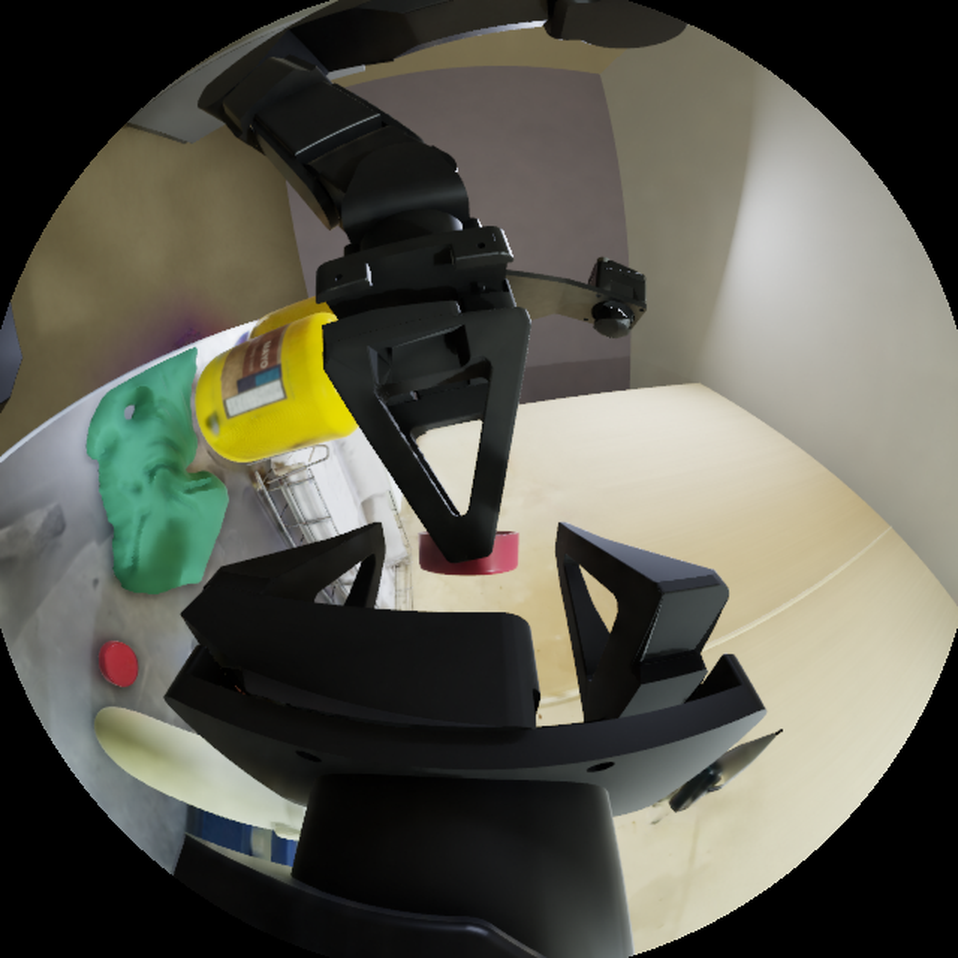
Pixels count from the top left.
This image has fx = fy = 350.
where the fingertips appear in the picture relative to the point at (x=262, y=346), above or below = Below.
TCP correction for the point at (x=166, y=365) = 13.2 inches to the left; 3.4 inches up.
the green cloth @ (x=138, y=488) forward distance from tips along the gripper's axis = 2.4 inches.
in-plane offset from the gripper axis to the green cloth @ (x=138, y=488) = 11.6 inches to the left; 0.4 inches down.
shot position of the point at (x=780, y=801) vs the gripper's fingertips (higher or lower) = Lower.
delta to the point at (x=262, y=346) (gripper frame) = 8.9 inches to the left; 3.3 inches up; 8.5 inches forward.
